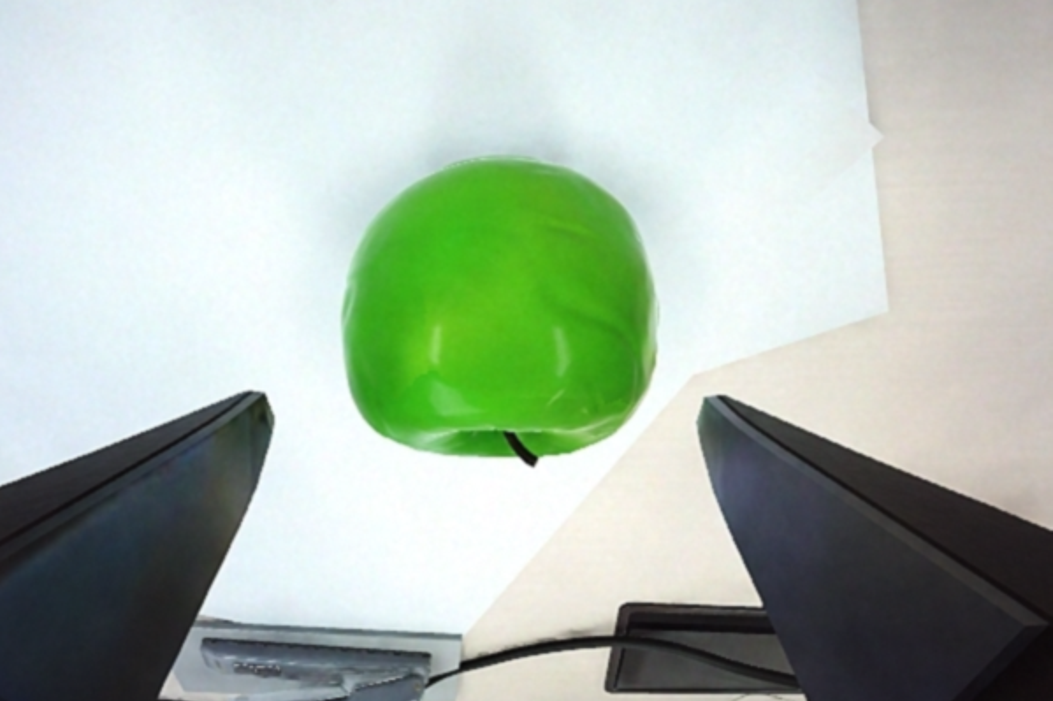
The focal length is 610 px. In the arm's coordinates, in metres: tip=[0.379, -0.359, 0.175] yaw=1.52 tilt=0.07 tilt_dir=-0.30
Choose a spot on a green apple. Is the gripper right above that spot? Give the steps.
Green apple: at (558, 296)
Spot straight below the gripper: (500, 217)
Error right in the image ≈ 0.011 m
Error up in the image ≈ 0.018 m (as if seen from straight overhead; perspective puts the point's pixel below the landing spot)
Image right, in the arm's axes = (cos(yaw), sin(yaw)) = (cos(1.52), sin(1.52)) = (0.051, 0.999)
Image up, in the arm's axes = (-sin(yaw), cos(yaw)) = (-0.999, 0.051)
Move = error right × image right + error up × image up = 0.011 × (0.051, 0.999) + 0.018 × (-0.999, 0.051) = (-0.017, 0.012) m
Target = tip + move = (0.379, -0.359) + (-0.017, 0.012) = (0.362, -0.347) m
Length of the move = √((-0.017)² + 0.012²) = 0.021 m
Lined up (within 0.02 m)? 0.021 ≥ 0.02, so no
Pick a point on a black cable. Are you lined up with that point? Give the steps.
Black cable: at (466, 664)
Spot straight below the gripper: (500, 217)
Error right in the image ≈ -0.018 m
Error up in the image ≈ -0.303 m
Image right, in the arm's axes = (cos(yaw), sin(yaw)) = (cos(1.52), sin(1.52)) = (0.051, 0.999)
Image up, in the arm's axes = (-sin(yaw), cos(yaw)) = (-0.999, 0.051)
Move = error right × image right + error up × image up = -0.018 × (0.051, 0.999) + (-0.303) × (-0.999, 0.051) = (0.302, -0.033) m
Target = tip + move = (0.379, -0.359) + (0.302, -0.033) = (0.681, -0.392) m
Length of the move = √(0.302² + (-0.033)²) = 0.304 m
Lined up (within 0.02 m)? 0.304 ≥ 0.02, so no
